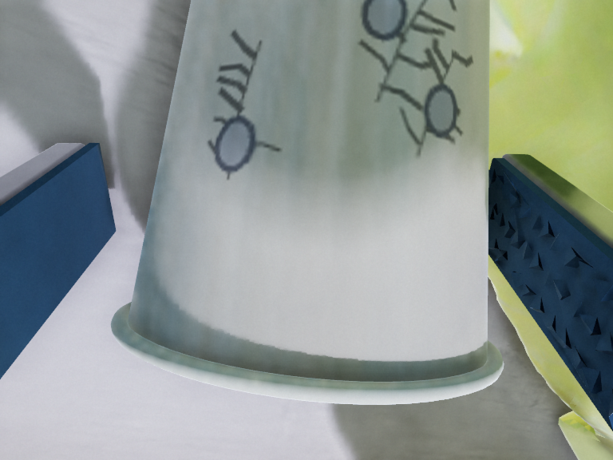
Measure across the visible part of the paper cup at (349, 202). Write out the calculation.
Physical span ≈ 5.4 cm
Endpoints: (151, 202), (488, 202)
Span in the image = 488 − 151 = 337 px
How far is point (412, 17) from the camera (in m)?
0.064
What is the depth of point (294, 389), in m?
0.055
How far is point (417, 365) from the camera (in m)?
0.062
